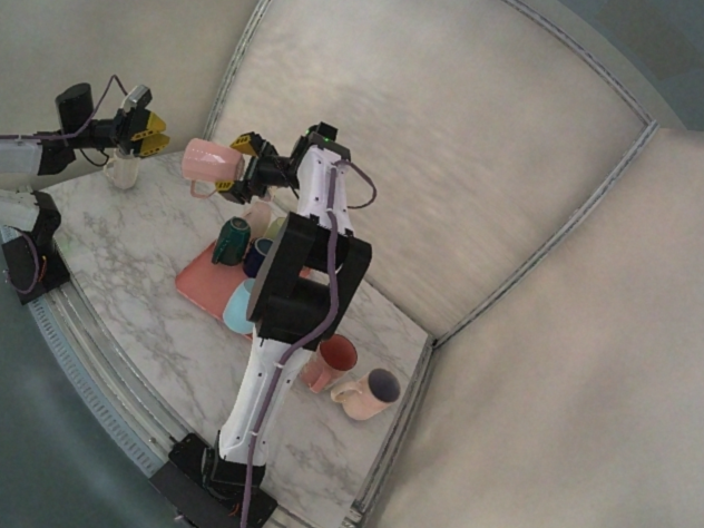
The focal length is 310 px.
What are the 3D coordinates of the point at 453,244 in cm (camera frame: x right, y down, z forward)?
(30.5, -5.8, 89.8)

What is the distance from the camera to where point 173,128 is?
0.93 metres

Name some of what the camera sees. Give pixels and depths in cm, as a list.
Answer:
- pink mug [217, 166]: 51.8 cm
- pale peach mug [387, 384]: 66.3 cm
- dark green mug [232, 244]: 71.9 cm

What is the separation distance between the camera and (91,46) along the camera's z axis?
44.4cm

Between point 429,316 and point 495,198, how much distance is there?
455 mm

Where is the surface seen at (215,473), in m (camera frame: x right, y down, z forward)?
(-0.179, 0.277, 0.317)

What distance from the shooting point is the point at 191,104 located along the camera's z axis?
0.92m

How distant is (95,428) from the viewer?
348 mm

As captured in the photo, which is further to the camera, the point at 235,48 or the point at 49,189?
the point at 235,48

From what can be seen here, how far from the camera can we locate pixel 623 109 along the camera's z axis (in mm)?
527

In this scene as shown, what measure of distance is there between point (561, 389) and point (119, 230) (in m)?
1.01

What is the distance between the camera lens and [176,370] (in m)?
0.52

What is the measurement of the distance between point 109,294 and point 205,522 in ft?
1.60

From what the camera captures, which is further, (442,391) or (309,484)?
(442,391)

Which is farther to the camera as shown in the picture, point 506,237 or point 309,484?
point 506,237

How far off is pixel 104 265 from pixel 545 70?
1182 millimetres

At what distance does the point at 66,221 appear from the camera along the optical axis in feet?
1.79

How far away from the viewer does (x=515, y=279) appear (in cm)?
82.5
